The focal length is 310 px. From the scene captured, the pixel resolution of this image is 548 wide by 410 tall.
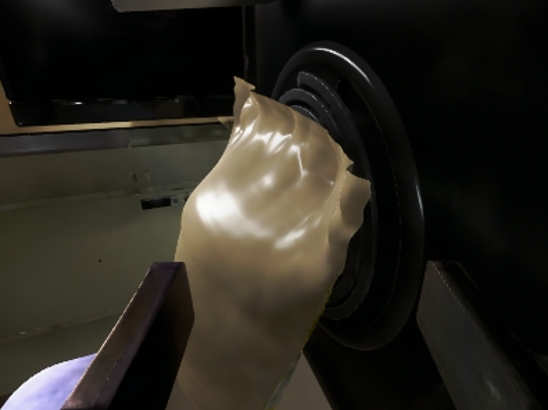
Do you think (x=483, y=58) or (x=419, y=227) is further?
(x=419, y=227)

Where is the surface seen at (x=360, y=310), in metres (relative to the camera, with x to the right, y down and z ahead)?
(0.063, 0.076, 0.223)

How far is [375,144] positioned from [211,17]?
366mm

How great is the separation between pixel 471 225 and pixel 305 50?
16.0 cm

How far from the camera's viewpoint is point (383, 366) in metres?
0.191

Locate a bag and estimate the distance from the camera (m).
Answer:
[267, 218], 0.170 m

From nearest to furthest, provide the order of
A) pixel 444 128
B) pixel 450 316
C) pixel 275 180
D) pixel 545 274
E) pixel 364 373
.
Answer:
pixel 450 316, pixel 545 274, pixel 444 128, pixel 275 180, pixel 364 373

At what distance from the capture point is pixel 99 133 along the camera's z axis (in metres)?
1.093

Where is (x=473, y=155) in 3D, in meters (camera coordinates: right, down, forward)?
(0.075, -0.019, 0.110)

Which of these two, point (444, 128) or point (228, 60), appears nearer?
point (444, 128)

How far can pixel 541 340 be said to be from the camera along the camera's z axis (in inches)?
3.93

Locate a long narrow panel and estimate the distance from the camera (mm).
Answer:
[67, 144], 1076 mm

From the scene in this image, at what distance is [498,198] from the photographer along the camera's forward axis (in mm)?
105

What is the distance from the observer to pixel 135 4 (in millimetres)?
169

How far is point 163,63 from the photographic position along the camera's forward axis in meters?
0.444

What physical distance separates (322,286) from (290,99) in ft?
0.487

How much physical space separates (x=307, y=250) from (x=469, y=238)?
0.219 feet

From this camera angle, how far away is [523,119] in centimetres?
9.2

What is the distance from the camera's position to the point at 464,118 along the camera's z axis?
0.365ft
